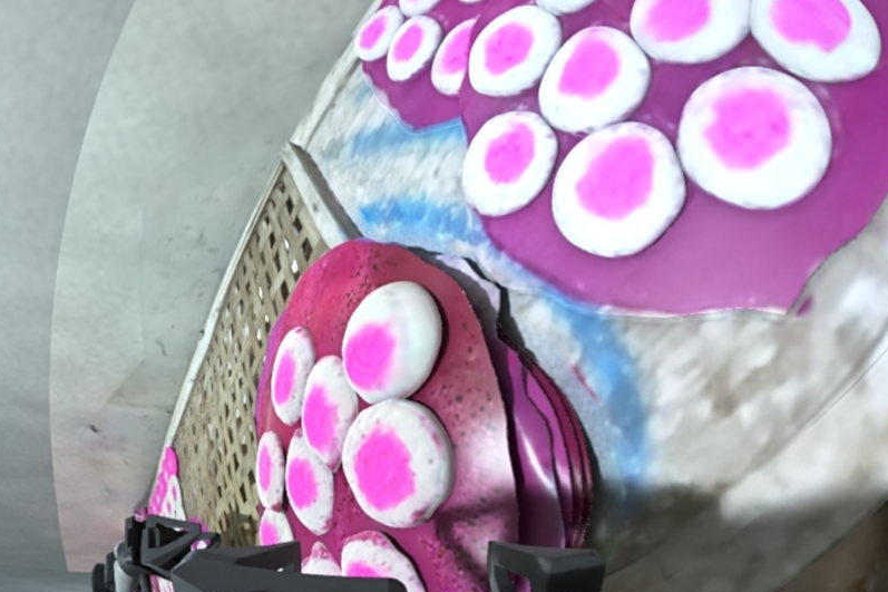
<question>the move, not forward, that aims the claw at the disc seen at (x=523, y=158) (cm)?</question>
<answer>You'd go 8.8 centimeters right and 22.5 centimeters up.</answer>
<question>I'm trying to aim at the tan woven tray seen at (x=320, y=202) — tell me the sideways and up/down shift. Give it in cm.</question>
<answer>Jog 8.1 centimeters left and 24.9 centimeters up.</answer>
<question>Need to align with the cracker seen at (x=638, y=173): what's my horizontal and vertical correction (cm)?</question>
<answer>It needs 13.6 centimeters right and 19.2 centimeters up.</answer>
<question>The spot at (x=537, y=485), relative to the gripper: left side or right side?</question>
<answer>For the spot at (x=537, y=485), it's right.</answer>
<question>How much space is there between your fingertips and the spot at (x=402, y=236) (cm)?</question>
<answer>The spot at (x=402, y=236) is 27.1 centimeters away.</answer>
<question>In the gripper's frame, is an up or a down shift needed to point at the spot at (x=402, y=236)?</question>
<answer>Move the gripper up.</answer>
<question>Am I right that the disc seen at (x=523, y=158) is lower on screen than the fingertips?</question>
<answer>No.</answer>
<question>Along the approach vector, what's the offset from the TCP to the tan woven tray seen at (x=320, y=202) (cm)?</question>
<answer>Approx. 25.4 centimeters.</answer>
